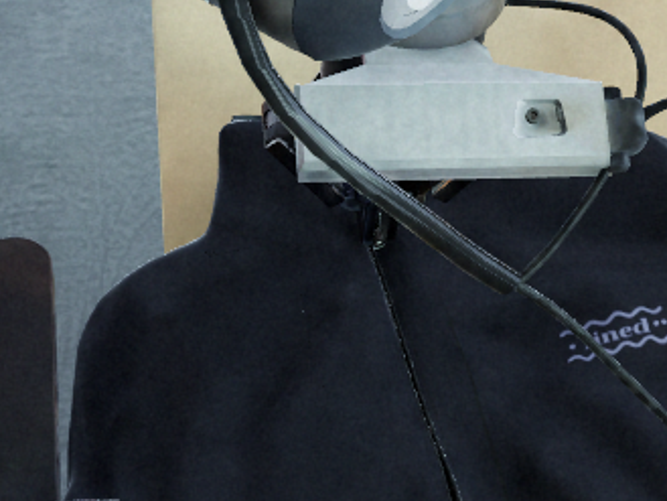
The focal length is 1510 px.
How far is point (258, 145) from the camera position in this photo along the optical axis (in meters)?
0.84

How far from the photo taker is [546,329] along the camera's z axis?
32.22 inches

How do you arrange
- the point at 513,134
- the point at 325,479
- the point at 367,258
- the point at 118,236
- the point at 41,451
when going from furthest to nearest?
the point at 118,236
the point at 367,258
the point at 325,479
the point at 41,451
the point at 513,134

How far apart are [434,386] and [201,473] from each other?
12.8 cm

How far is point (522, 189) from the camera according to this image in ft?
2.78

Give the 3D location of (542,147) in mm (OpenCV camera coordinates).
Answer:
(88, -44, 635)

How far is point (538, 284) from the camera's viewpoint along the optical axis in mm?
827

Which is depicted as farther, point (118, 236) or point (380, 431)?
point (118, 236)

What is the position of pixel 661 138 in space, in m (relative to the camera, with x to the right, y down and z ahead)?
(0.192, -0.065, 0.875)

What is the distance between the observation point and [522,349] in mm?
815

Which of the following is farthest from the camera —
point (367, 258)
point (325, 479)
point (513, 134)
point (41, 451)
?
point (367, 258)

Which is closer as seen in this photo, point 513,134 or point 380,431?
point 513,134

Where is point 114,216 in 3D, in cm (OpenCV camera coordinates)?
(-25.1, -4.0, 177.3)

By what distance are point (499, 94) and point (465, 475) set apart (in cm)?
22.2

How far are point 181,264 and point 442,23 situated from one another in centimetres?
23.9

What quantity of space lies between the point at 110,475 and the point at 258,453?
0.08 meters

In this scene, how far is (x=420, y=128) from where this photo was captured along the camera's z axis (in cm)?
63.2

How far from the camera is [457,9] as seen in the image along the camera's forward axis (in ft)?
2.10

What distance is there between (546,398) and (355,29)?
1.038 feet

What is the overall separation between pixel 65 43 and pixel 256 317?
47.54 inches

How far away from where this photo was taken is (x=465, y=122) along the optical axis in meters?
0.64

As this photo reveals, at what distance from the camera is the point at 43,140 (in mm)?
1837

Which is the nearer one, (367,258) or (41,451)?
(41,451)
